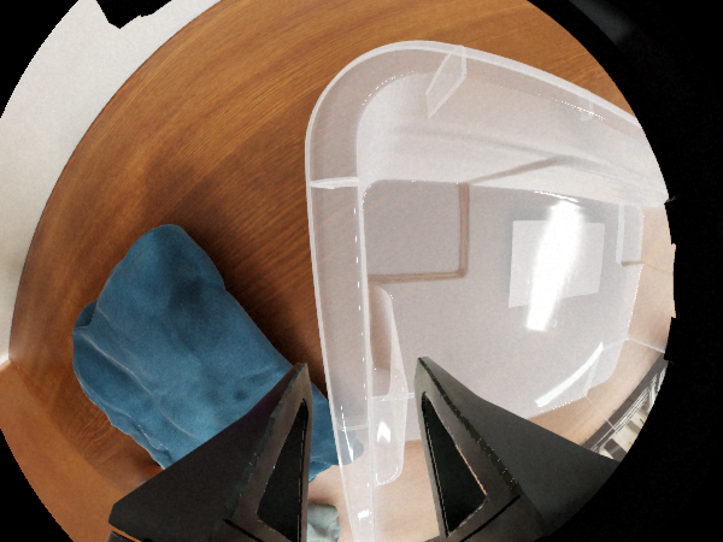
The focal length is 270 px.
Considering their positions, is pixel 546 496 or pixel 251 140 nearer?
pixel 546 496

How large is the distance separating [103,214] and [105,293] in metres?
0.103

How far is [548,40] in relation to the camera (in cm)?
15.6

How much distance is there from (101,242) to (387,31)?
0.300 meters

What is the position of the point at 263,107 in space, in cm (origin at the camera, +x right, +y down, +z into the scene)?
(-7.0, -11.5, 16.1)

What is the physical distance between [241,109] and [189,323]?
0.149 metres

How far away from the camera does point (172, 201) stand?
0.169 m

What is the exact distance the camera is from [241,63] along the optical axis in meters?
0.150

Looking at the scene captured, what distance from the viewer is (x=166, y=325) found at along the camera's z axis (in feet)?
0.414

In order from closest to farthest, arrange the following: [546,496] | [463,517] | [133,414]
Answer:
1. [546,496]
2. [463,517]
3. [133,414]

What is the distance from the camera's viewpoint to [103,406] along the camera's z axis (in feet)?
0.426

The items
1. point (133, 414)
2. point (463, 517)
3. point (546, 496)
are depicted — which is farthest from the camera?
point (133, 414)

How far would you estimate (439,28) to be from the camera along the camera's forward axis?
154 millimetres

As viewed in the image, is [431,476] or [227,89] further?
[227,89]

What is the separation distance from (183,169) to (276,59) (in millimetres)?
107

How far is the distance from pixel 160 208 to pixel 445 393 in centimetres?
22.1

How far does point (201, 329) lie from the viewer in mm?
136

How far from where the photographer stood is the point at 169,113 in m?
0.152

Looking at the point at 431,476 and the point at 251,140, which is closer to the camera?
the point at 431,476

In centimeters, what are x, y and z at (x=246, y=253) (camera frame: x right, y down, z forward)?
(-8.2, -1.3, 18.3)

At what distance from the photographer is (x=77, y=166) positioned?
147mm

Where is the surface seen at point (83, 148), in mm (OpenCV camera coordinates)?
(-266, -118, 144)

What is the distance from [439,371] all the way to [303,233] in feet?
0.444
